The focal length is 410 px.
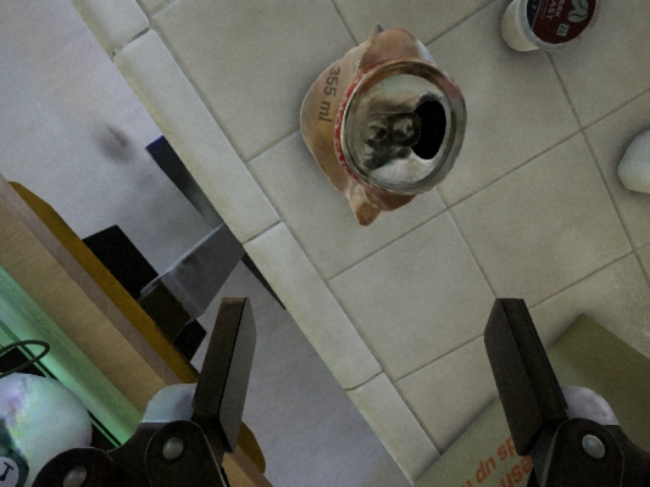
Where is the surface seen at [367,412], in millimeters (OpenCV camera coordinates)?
(38, 148, 363)

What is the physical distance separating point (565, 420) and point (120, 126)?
1.34 meters

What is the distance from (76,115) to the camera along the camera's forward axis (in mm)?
1200

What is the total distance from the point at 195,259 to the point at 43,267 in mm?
355

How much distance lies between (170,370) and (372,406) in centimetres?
31.4

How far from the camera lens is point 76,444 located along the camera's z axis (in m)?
0.49

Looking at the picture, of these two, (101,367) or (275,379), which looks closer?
(101,367)

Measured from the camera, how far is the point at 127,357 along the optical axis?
526mm

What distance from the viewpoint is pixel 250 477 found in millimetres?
580

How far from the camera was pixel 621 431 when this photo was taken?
9.1 cm

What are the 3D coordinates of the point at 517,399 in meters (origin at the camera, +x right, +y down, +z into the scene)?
(0.050, 0.041, 0.106)

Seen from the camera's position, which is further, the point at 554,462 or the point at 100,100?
the point at 100,100

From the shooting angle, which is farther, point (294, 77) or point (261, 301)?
point (261, 301)

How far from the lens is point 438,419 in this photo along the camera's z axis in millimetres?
366

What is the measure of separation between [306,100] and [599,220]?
0.799 feet

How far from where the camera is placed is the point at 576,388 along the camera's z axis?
3.91 inches

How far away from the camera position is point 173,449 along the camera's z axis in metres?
0.09
